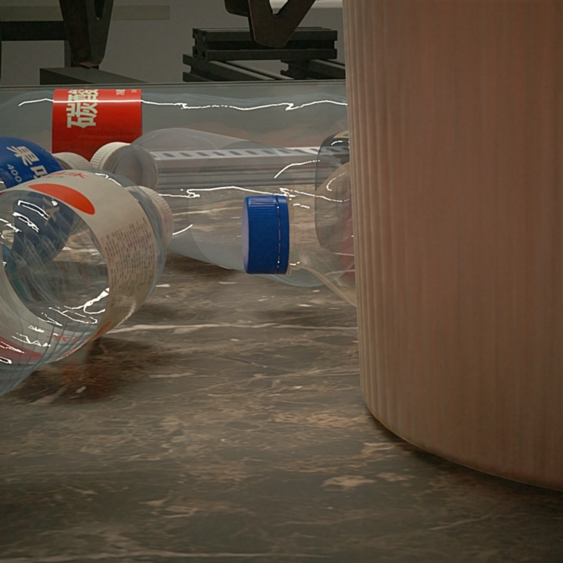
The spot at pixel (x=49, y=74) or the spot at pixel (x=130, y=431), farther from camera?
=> It's the spot at pixel (x=49, y=74).
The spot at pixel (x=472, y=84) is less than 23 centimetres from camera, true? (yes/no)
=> no
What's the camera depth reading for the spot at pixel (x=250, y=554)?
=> Approximately 45.9 centimetres.
